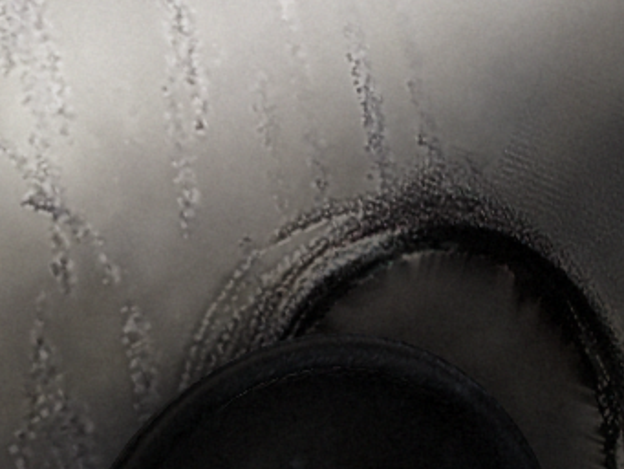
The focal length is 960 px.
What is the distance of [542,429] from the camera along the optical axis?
0.20m

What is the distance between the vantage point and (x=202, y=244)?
179 millimetres

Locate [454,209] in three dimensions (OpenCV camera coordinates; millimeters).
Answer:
(30, -5, 200)

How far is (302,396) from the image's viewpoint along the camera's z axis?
0.16 m

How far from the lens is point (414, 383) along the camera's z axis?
164 mm

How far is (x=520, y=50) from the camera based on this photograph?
0.21 meters

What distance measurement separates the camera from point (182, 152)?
180 mm

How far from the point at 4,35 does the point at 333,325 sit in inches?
3.20

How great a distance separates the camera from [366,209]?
0.632 ft

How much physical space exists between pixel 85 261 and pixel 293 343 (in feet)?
0.14

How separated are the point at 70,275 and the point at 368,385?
5.6cm

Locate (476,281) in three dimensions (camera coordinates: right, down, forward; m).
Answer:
(0.034, 0.010, 0.199)

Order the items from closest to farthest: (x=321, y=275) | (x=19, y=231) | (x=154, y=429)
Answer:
(x=154, y=429) → (x=19, y=231) → (x=321, y=275)

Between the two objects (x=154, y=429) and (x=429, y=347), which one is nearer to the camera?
(x=154, y=429)

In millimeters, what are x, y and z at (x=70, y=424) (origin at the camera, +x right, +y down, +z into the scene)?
(-42, 33, 164)

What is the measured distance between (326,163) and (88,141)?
4.7 cm

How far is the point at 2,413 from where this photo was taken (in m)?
0.16

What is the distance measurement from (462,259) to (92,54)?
8.4 cm

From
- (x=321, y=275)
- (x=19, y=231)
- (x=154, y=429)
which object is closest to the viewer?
(x=154, y=429)

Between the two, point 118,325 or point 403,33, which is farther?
point 403,33

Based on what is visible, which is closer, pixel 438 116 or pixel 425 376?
pixel 425 376

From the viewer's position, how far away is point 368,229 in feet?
0.63
